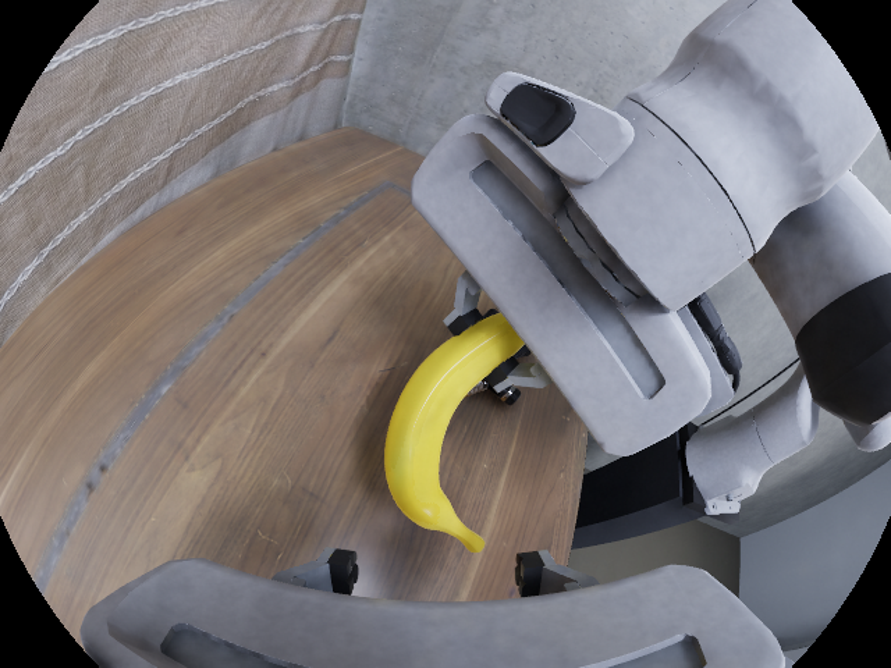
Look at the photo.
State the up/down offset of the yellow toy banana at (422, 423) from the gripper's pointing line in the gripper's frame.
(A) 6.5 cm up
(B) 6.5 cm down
A

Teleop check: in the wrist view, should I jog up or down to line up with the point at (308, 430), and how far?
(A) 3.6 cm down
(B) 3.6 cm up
B

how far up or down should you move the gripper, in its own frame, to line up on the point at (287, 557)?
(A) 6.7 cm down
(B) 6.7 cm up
A

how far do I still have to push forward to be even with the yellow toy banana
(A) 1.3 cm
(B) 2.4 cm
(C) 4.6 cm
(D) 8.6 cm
C

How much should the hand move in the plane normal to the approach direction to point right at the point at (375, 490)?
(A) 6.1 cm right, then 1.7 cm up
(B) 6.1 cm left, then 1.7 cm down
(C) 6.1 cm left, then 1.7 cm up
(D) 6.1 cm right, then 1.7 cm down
B

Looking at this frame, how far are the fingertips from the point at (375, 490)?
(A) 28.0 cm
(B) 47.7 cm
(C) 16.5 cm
C

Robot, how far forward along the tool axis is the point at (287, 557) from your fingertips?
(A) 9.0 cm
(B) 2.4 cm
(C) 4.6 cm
A

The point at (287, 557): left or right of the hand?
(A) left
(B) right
A

